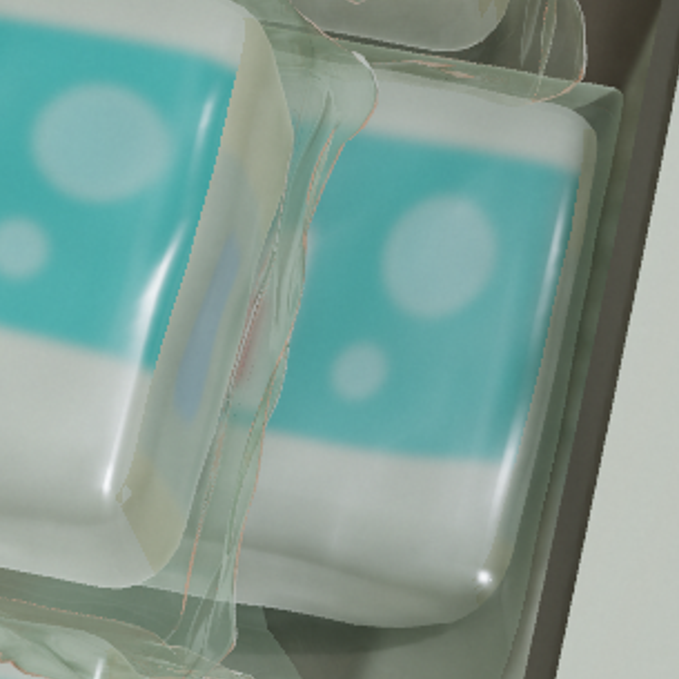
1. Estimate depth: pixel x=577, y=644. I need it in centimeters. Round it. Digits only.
20
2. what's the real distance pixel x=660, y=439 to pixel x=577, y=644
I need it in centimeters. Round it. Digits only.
1
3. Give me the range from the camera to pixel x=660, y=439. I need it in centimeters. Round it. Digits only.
21
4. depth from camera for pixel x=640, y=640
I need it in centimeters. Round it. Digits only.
21
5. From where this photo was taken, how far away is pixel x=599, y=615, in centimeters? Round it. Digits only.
20
